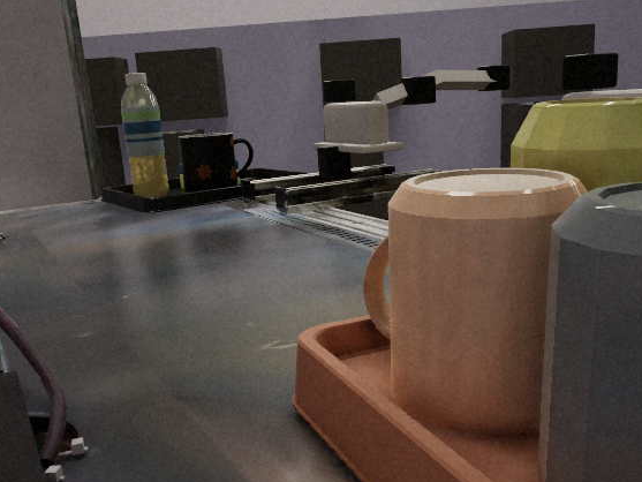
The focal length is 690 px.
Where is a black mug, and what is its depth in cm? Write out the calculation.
Location: (213, 150)
Opposite edges: (181, 164), (253, 155)
Size in the image = √((253 - 181)² + (164 - 155)²) = 73 px
Physical size ≈ 11.7 cm
Depth = focal length × physical size / size in the image = 690 × 11.7 / 73 = 110.6 cm
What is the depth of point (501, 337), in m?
0.241
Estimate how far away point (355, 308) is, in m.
0.482
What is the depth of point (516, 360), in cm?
24.4
